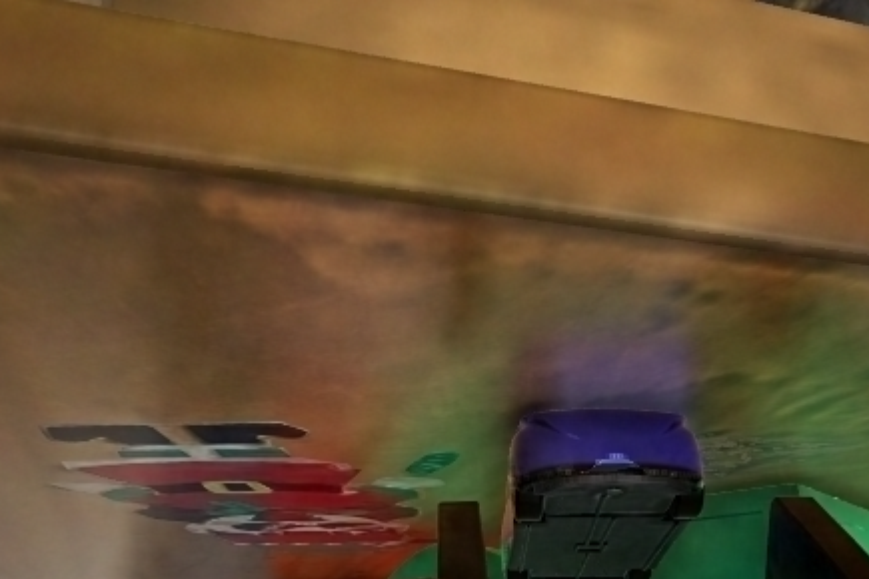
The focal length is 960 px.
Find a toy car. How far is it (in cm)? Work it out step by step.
Location: (584, 536)
Endpoints: (505, 499), (702, 499)
Size in the image = 702 − 505 = 197 px
Actual size ≈ 3.3 cm
Depth = focal length × actual size / size in the image = 960 × 3.3 / 197 = 16.1 cm
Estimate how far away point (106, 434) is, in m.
0.18
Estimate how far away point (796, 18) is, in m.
0.18
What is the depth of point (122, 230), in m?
0.10
